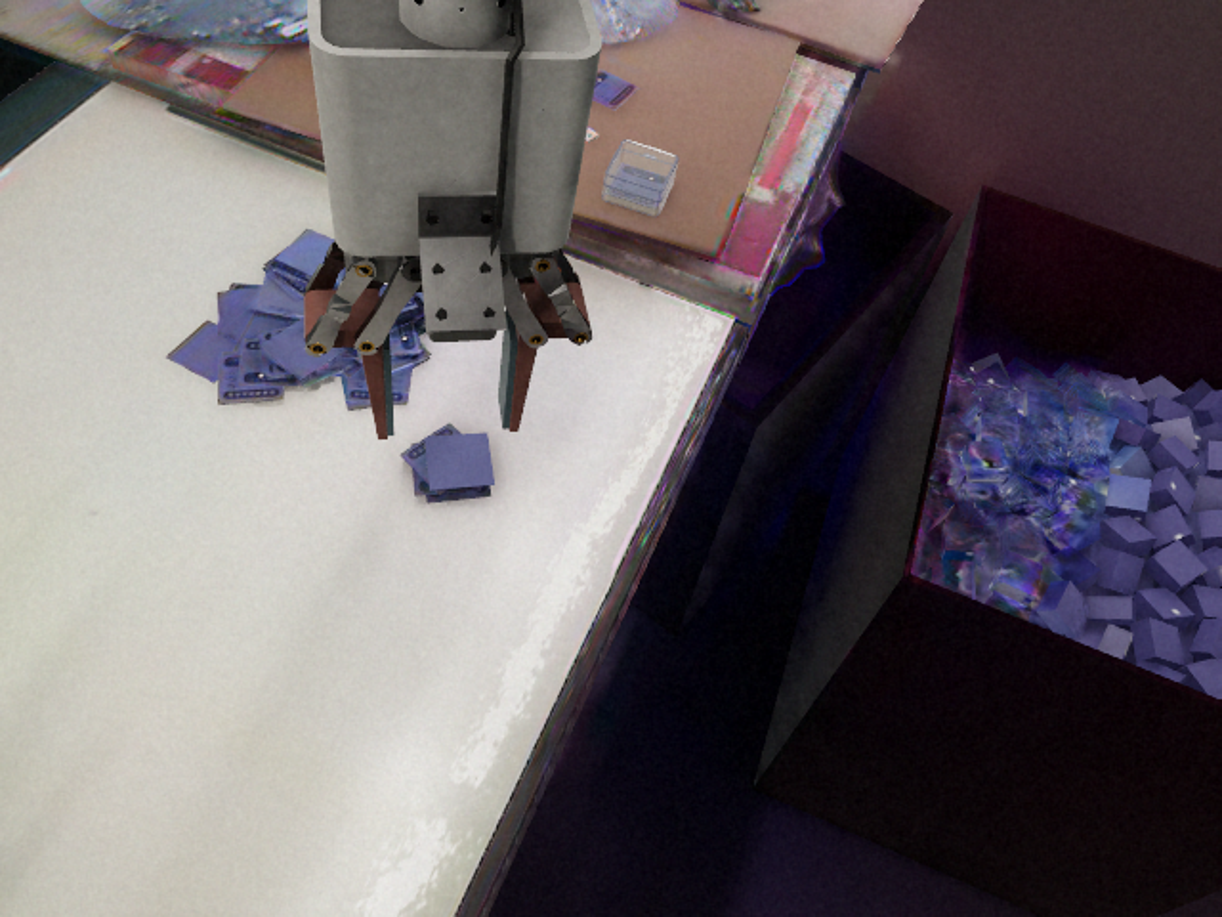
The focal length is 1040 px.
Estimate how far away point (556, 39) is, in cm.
31.7
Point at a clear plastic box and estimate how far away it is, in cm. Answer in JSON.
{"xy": [627, 170], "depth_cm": 61.6}
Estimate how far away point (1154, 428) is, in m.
1.09
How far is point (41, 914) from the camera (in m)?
0.39
